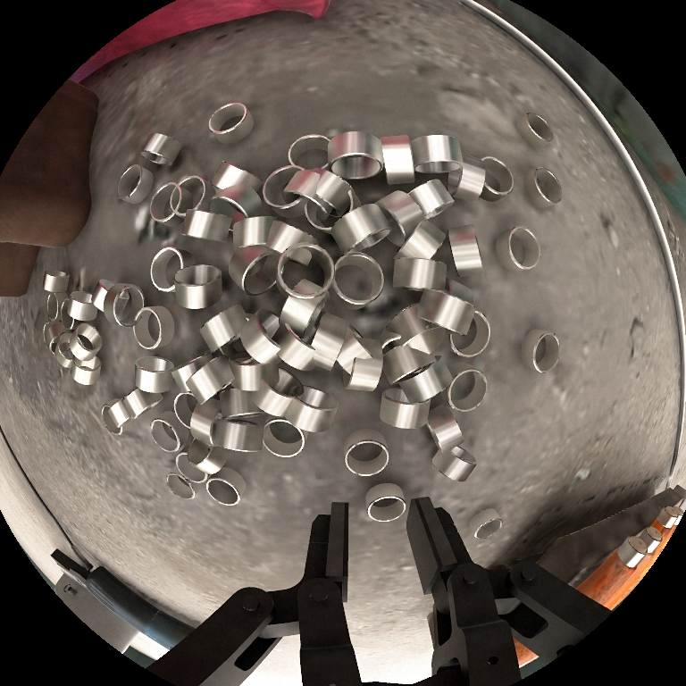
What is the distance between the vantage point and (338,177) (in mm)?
69

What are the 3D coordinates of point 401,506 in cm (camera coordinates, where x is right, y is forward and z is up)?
(2.6, 10.0, -7.4)

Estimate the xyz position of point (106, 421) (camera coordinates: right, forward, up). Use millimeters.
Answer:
(-125, 95, -41)

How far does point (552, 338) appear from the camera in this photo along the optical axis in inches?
3.44

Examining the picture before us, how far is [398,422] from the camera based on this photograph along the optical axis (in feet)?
0.271

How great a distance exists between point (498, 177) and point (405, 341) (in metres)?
0.084

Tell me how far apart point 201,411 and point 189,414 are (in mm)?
25

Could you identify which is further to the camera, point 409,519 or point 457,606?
point 409,519

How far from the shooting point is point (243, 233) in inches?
2.84

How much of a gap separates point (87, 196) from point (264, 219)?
0.401 ft

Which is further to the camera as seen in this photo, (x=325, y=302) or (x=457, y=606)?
(x=325, y=302)

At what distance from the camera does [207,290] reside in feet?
0.253

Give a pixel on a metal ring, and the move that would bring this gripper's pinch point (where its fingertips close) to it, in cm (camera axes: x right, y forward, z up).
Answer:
(396, 492), offset (0.8, 1.2, 0.9)

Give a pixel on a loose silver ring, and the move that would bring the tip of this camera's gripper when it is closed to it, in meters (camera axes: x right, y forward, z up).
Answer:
[324,261], offset (-0.021, -0.009, 0.099)

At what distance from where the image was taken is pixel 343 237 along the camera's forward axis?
7.2cm

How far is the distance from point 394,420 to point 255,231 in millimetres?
74

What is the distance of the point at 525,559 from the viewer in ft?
0.397

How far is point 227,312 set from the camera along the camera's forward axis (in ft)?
0.257
